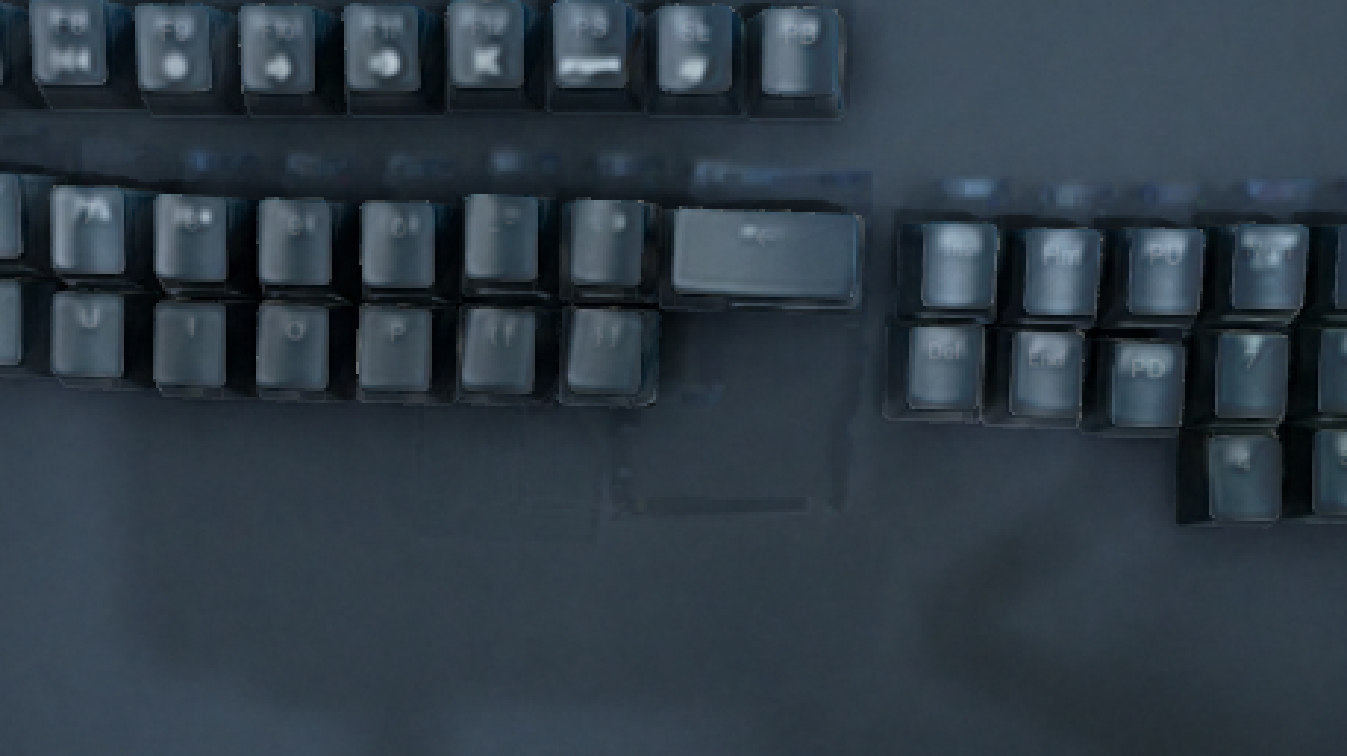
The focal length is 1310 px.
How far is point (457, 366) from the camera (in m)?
0.24
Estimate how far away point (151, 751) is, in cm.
24.4
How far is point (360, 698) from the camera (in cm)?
24.3
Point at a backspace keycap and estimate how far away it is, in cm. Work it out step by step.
Position in the image: (757, 248)
Edges: (659, 258), (864, 264)
Apparent size = sqrt((864 - 659)^2 + (264 - 258)^2) = 205 px
True size ≈ 3.6 cm
Distance = focal length * true size / apparent size = 1310 * 3.6 / 205 = 23.0 cm
